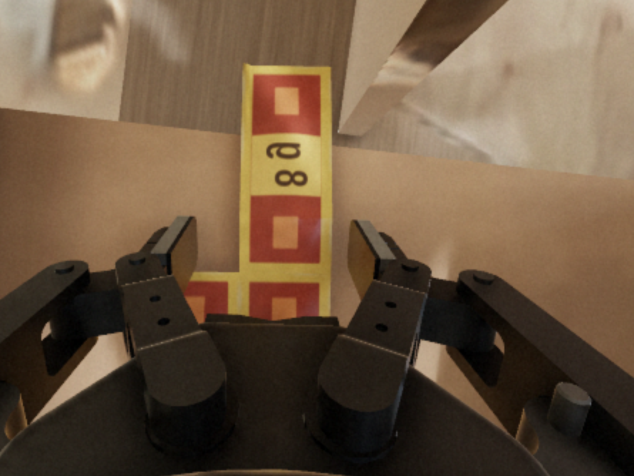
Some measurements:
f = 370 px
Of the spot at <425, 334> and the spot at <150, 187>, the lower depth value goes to the spot at <425, 334>.
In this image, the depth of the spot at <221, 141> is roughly 16.2 cm.
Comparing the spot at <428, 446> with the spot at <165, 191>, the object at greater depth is the spot at <165, 191>.
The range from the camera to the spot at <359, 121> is 28.8 cm.
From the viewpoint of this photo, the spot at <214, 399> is 5.6 cm away.
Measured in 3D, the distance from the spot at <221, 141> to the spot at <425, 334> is 11.3 cm.
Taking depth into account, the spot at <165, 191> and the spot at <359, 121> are 17.7 cm apart.
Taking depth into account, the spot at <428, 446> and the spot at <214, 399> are 3.3 cm apart.
